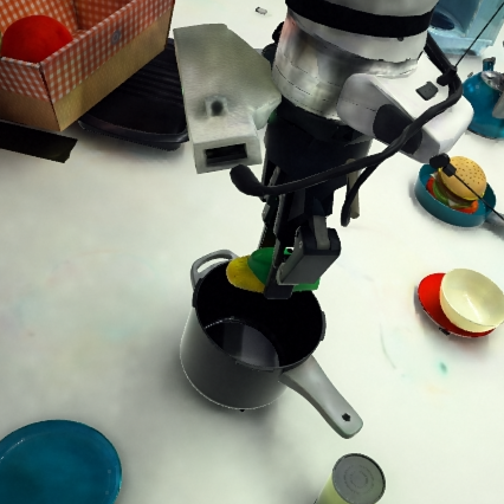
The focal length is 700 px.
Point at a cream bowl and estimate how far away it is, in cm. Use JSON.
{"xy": [490, 309], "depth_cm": 79.0}
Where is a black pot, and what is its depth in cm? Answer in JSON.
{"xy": [241, 324], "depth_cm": 67.5}
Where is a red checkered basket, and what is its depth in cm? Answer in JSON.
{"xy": [47, 94], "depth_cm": 73.0}
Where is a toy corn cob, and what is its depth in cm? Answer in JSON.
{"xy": [253, 278], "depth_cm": 54.3}
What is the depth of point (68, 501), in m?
0.513
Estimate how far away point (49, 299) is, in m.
0.643
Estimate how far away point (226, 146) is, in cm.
38.3
